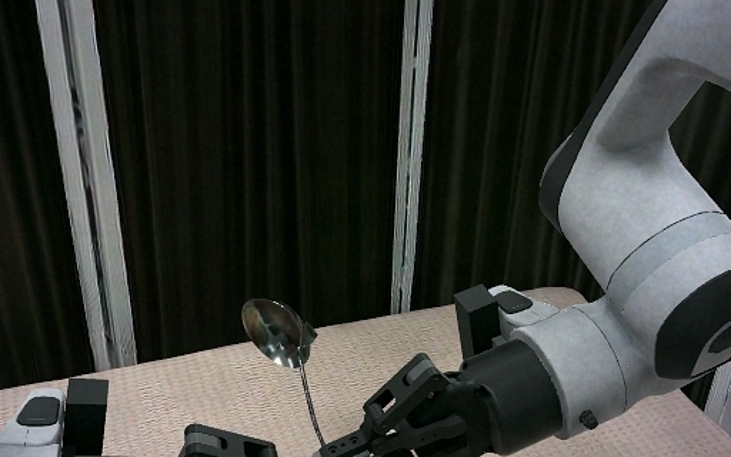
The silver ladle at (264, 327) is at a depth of 0.75 m.
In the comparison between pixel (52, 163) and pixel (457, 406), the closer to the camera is pixel (457, 406).
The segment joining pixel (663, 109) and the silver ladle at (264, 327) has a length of 0.38 m.
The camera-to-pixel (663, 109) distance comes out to 0.55 m.
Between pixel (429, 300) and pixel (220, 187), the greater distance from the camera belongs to pixel (429, 300).
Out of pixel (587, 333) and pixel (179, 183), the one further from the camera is pixel (179, 183).
